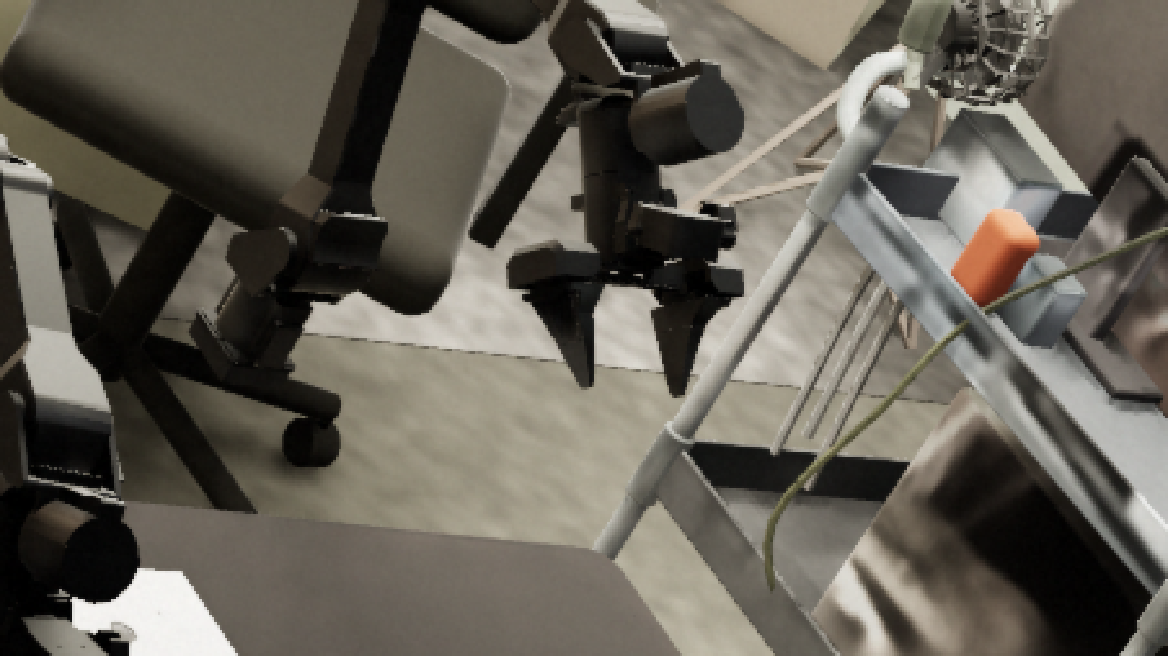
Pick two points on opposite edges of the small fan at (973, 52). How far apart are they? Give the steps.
Actual span ~ 10.9 cm
Opposite edges: (930, 52), (1048, 52)
Span in pixels = 1048 - 930 = 118 px
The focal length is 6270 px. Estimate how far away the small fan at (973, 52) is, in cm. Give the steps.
Depth = focal length * actual span / span in pixels = 6270 * 10.9 / 118 = 579.2 cm
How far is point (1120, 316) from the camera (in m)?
5.69
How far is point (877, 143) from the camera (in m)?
5.62
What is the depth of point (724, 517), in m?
5.75
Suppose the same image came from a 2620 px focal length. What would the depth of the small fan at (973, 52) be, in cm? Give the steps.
Depth = focal length * actual span / span in pixels = 2620 * 10.9 / 118 = 242.0 cm
